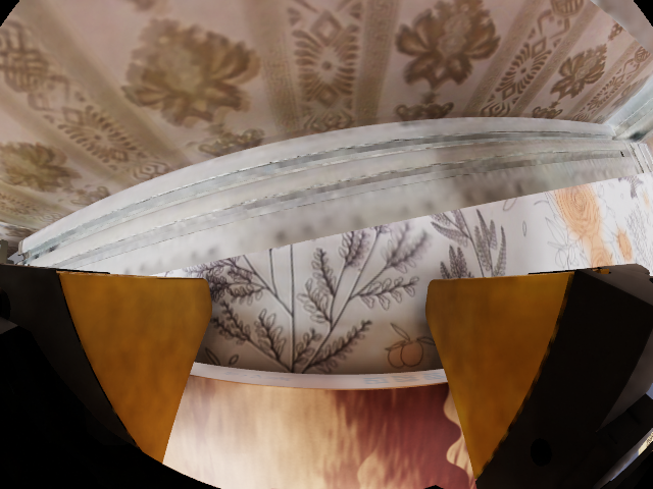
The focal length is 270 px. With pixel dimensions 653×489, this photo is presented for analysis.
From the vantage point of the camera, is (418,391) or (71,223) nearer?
(418,391)

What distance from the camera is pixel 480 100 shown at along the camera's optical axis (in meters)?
0.163

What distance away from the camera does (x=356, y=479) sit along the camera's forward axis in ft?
0.203

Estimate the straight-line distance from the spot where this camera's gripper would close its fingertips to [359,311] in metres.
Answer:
0.016

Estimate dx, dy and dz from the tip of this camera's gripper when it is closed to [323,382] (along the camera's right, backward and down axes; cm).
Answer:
(0.3, 1.4, 2.4)

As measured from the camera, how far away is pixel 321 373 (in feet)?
0.290

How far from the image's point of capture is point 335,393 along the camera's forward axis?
0.228ft

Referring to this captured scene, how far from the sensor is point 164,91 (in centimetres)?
10.7

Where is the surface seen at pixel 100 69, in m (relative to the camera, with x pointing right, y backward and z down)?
(-0.106, -0.075, -0.082)

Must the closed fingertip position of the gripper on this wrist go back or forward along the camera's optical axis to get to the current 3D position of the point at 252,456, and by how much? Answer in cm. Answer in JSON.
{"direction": "back", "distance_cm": 2.6}

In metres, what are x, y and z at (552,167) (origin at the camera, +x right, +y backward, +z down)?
(0.149, -0.130, -0.051)

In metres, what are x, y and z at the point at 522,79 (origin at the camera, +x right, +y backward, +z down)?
(0.146, -0.137, -0.122)

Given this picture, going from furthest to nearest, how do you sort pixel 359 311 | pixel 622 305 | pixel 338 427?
pixel 359 311, pixel 338 427, pixel 622 305

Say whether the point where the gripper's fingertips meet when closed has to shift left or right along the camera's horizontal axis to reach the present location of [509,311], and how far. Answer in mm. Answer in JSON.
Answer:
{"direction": "right", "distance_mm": 40}

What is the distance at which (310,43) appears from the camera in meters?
0.105

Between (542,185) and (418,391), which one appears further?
(542,185)

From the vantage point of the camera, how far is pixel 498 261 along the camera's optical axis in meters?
0.097

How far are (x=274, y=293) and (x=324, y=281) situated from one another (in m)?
0.019

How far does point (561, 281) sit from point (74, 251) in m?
0.217

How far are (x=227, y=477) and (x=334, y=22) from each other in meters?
0.185

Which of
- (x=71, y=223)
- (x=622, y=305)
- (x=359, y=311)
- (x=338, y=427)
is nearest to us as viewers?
(x=622, y=305)

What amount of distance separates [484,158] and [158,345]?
0.169 m

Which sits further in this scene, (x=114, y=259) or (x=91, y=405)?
(x=114, y=259)

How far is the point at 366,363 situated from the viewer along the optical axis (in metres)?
0.089

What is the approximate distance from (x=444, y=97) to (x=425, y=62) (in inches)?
1.63

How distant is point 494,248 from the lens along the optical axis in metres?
0.098

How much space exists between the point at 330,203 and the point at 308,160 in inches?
2.30
